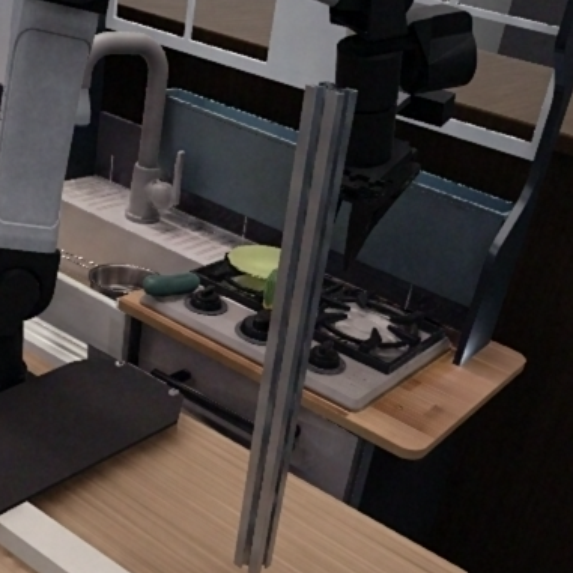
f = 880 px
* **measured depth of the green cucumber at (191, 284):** 99.0cm
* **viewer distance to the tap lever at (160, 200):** 118.2cm
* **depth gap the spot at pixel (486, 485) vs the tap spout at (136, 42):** 16.6cm
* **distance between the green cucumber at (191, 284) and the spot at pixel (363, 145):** 28.0cm
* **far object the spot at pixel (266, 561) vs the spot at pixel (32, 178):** the spot at pixel (32, 178)
